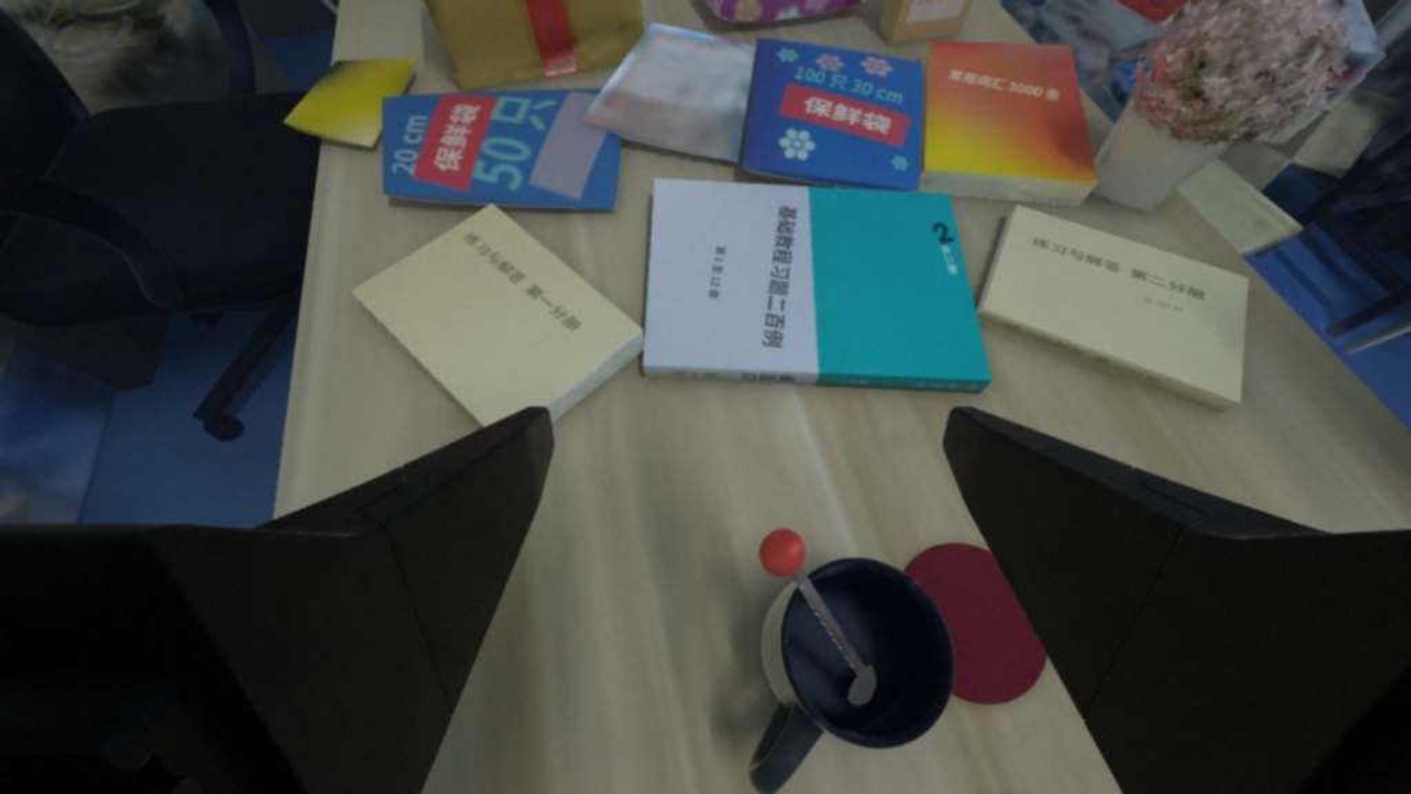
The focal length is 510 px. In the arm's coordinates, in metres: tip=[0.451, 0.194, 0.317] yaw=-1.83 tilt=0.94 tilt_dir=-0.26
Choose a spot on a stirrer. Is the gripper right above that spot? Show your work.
Stirrer: at (783, 545)
Spot straight below the gripper: (720, 582)
Gap right in the picture ≈ 0.026 m
Gap up in the picture ≈ 0.003 m
Picture right, in the arm's axes = (cos(yaw), sin(yaw)) = (cos(-1.83), sin(-1.83)) = (-0.256, -0.967)
Picture up, in the arm's axes = (-sin(yaw), cos(yaw)) = (0.967, -0.256)
Move = gap right * picture right + gap up * picture up = 0.026 * (-0.256, -0.967) + 0.003 * (0.967, -0.256) = (-0.004, -0.026) m
Goal = tip + move = (0.451, 0.194) + (-0.004, -0.026) = (0.447, 0.168) m
Distance to move = sqrt((-0.004)^2 + (-0.026)^2) = 0.026 m
Lined up (within 0.02 m)? 0.026 >= 0.02, so no
